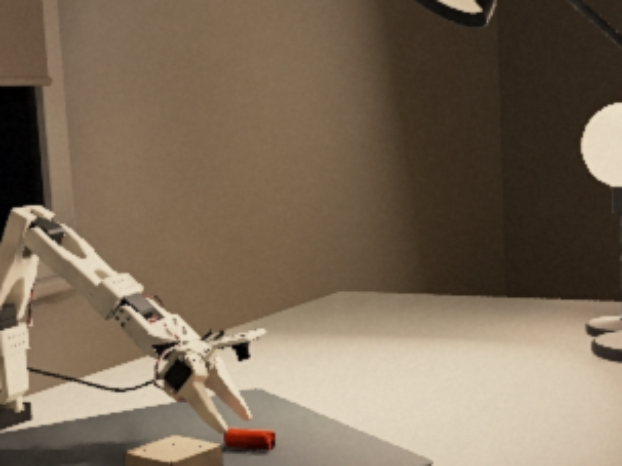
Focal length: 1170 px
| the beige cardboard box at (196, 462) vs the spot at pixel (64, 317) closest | the beige cardboard box at (196, 462) |
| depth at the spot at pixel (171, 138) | 8.3 feet |
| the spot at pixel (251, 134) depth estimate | 9.2 feet |
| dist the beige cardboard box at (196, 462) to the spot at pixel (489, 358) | 2.0 feet |
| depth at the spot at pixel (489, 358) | 5.2 feet |
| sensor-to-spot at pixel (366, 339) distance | 5.7 feet |
